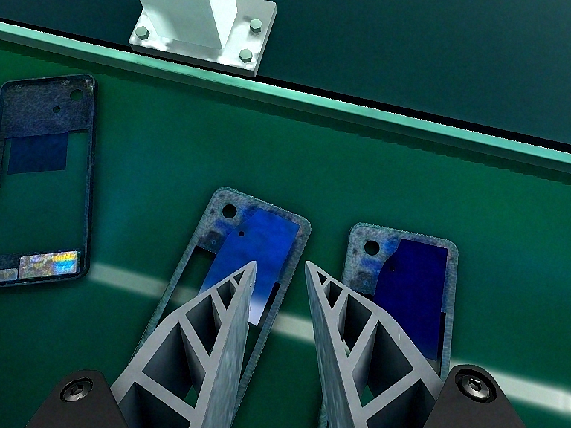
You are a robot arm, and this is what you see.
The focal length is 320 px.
From the camera, how far is the spot at pixel <413, 217>? Answer in a sentence.
I'd say 9.2 in.
From the camera, how far is the spot at pixel <419, 279>? Answer in a sentence.
I'd say 8.5 in.
From the camera, how far is the spot at pixel <78, 59>? Answer in a sentence.
I'd say 10.6 in.
From the camera, how far is the spot at pixel <289, 186>? Answer in a sentence.
I'd say 9.4 in.
From the camera, how far is the spot at pixel <471, 414>? Answer in a sentence.
I'd say 1.8 in.
